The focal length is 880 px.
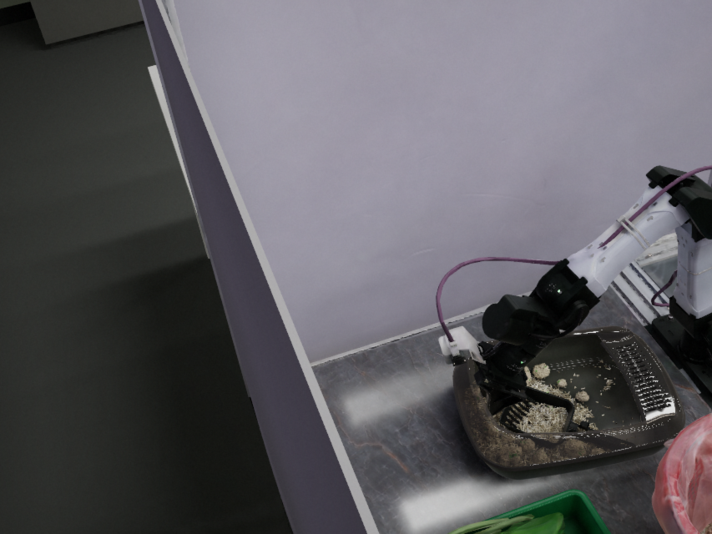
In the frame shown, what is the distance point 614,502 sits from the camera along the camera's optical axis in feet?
4.708

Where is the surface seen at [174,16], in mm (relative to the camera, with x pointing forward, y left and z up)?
(1203, 249, 343)

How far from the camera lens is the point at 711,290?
148.6 cm

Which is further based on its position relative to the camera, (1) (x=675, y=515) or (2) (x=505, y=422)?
(2) (x=505, y=422)

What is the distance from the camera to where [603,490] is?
1.454 meters

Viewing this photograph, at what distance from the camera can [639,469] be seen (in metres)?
1.476

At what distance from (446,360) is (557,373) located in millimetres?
333

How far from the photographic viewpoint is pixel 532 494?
57.46 inches

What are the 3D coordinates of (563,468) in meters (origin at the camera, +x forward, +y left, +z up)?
(1.444, -0.335, -0.327)

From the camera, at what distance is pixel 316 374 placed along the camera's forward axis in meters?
1.696

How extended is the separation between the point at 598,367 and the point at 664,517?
1.553 feet

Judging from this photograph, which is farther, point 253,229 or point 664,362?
point 664,362

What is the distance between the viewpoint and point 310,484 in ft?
2.301

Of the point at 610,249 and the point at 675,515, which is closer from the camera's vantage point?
the point at 675,515

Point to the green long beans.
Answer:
[496,527]

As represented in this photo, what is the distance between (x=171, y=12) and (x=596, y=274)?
2.363ft

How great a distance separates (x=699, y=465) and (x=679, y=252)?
0.362 m

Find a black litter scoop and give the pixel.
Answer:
(570, 426)

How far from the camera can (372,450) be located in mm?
1552
